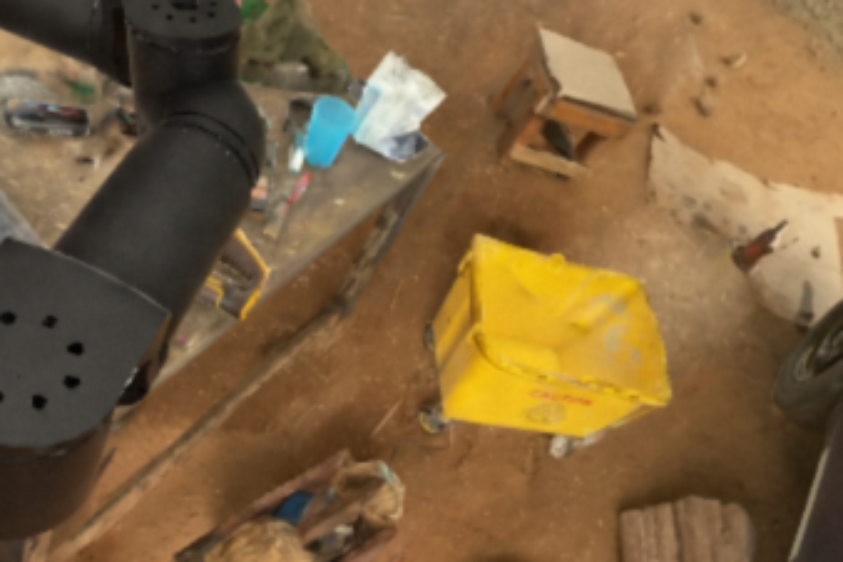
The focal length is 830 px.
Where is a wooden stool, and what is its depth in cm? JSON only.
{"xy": [570, 88], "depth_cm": 251.5}
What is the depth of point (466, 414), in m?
1.922
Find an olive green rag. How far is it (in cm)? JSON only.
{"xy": [274, 50], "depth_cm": 139.0}
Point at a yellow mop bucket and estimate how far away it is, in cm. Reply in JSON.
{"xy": [550, 351], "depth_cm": 222.5}
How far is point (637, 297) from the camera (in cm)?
210.1
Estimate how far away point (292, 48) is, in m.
1.414
